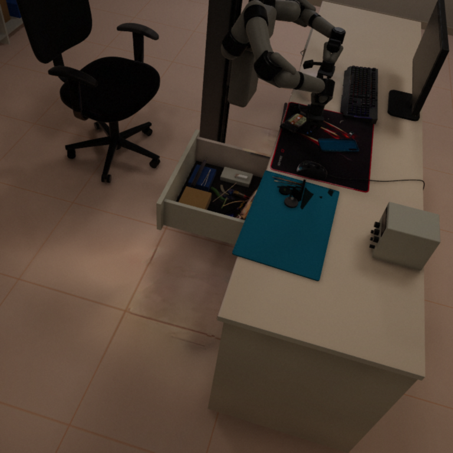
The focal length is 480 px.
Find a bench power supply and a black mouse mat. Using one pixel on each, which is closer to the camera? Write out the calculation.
Bench power supply: at (407, 228), depth ≈ 153.3 cm
Black mouse mat: at (290, 160), depth ≈ 194.0 cm
Compare the depths: 153.3 < 194.0
Closer to the camera: bench power supply
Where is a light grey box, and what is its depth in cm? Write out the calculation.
Position in the image: (225, 177)
Opposite edges: (221, 173), (251, 180)
Span in pixels = √((251 - 221)² + (180 - 173)²) = 31 px
Real span ≈ 13.1 cm
Depth = focal length × real span / span in pixels = 480 × 13.1 / 31 = 202.8 cm
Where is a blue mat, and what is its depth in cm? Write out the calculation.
Position in the image: (291, 246)
Opposite edges: (249, 211), (329, 236)
Span in pixels = √((329 - 249)² + (236 - 211)²) = 84 px
Real span ≈ 29.9 cm
Depth = focal length × real span / span in pixels = 480 × 29.9 / 84 = 170.9 cm
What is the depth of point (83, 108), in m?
2.455
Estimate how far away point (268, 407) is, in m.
1.826
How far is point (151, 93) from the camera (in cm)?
264.0
